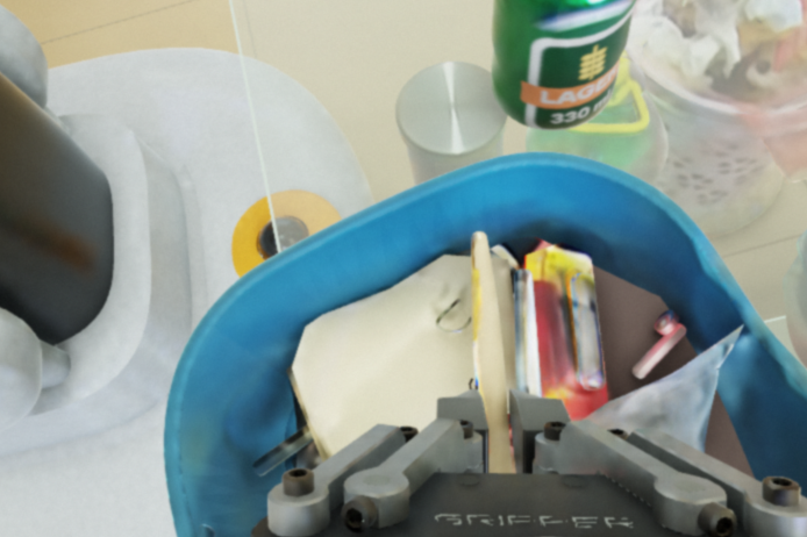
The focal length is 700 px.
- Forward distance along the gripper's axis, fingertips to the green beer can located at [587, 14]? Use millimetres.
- around 82 millimetres
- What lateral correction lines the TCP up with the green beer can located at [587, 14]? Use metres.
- right 0.044 metres
